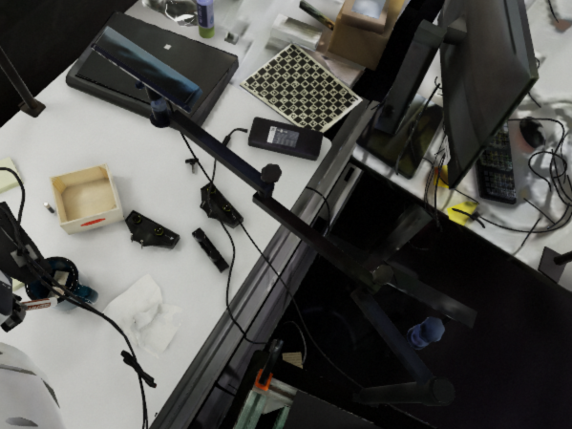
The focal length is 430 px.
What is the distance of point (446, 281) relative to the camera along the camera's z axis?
1932 millimetres

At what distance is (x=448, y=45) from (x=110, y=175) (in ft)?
2.909

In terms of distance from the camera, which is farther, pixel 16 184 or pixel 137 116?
pixel 137 116

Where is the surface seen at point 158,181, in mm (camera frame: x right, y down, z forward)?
(-331, -87, 1114)

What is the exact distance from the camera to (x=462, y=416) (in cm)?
170.5

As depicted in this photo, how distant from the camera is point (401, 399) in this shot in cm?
72.8

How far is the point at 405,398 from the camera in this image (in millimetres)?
710

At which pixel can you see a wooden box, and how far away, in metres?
(76, 203), 1.060 metres

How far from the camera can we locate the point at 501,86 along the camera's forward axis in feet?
2.520

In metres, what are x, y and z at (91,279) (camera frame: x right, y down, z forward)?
(-0.452, 0.151, 0.993)

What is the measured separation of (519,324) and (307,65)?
1.474 m

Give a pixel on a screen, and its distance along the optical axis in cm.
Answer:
(487, 32), 83.5 cm

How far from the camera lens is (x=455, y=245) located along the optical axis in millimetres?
2012

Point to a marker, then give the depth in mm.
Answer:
[52,303], 820 mm

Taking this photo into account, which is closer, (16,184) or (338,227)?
(16,184)

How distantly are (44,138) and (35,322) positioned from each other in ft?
1.583

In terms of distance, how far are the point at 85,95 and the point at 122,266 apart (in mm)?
519

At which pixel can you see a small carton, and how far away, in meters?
[370,10], 1.223 meters

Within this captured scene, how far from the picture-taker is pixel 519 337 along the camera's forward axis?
73.42 inches

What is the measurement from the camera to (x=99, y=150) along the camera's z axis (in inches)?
44.49

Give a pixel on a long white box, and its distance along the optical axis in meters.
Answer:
(284, 29), 1.331 meters

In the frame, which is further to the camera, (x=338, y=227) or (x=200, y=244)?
(x=338, y=227)

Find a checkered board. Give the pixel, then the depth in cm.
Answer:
(300, 99), 126.7 cm
